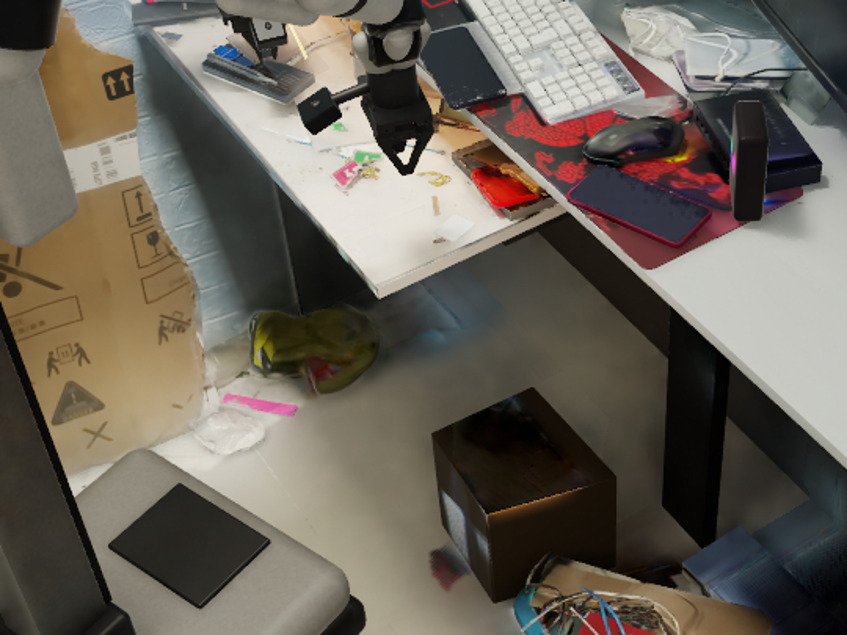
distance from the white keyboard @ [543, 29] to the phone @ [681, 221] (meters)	0.4
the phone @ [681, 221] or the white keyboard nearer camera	phone
